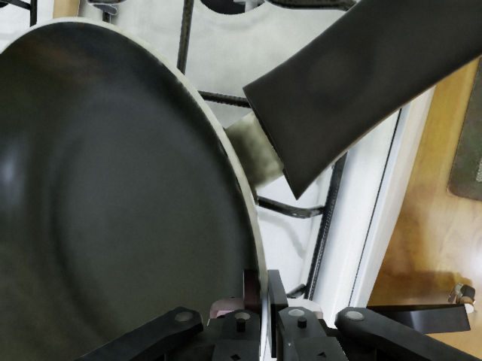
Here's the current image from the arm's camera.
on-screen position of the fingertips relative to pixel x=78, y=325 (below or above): above
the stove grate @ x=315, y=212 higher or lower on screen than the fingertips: higher
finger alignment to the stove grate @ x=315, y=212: 36 mm right, 26 mm up
